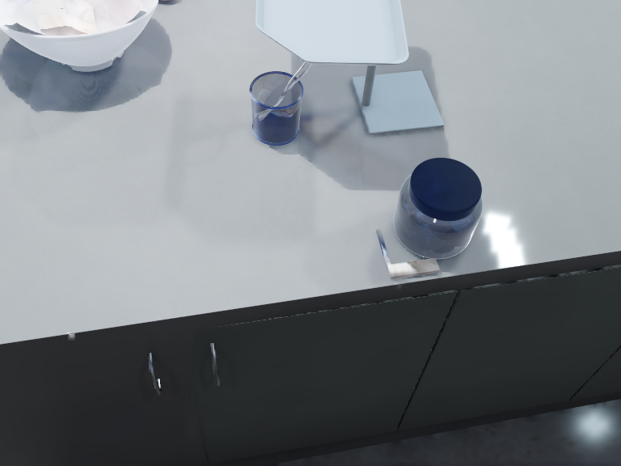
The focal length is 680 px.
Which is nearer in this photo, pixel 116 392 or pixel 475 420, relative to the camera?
pixel 116 392

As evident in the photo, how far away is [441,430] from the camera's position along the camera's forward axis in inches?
73.13

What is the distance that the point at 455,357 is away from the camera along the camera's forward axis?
1.43 m

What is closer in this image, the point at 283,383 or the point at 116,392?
the point at 116,392

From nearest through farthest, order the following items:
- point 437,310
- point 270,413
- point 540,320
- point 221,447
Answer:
point 437,310 < point 540,320 < point 270,413 < point 221,447

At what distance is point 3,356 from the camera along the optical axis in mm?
1059

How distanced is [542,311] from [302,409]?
1.823ft

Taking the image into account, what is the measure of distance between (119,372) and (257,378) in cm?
27.0

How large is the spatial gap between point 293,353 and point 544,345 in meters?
0.58

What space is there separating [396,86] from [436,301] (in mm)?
464

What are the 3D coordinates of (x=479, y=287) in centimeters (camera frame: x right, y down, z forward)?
(29.4, 9.5, 118.9)

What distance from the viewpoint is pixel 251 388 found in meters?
1.36

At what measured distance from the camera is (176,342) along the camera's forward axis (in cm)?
113.6

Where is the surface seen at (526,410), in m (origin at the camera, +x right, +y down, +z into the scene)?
(0.592, 0.486, 1.862)

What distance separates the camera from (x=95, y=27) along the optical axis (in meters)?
1.41

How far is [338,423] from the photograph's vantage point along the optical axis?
1627mm

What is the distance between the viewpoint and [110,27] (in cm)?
142.5

